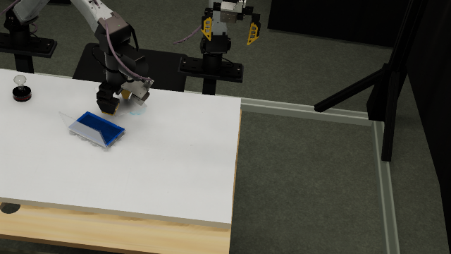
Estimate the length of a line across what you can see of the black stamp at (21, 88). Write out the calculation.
Physical size ≈ 7.2 cm
Endpoints: (21, 74), (21, 99)
Apparent size = 99 − 74 = 25 px
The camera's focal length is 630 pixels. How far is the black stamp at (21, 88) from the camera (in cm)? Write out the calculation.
Depth = focal length × physical size / apparent size = 630 × 7.2 / 25 = 181.4 cm
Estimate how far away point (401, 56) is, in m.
2.767
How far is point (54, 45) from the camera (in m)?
2.060
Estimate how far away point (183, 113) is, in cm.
187.7
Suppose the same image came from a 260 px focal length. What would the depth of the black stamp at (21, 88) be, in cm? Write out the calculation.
Depth = focal length × physical size / apparent size = 260 × 7.2 / 25 = 74.9 cm
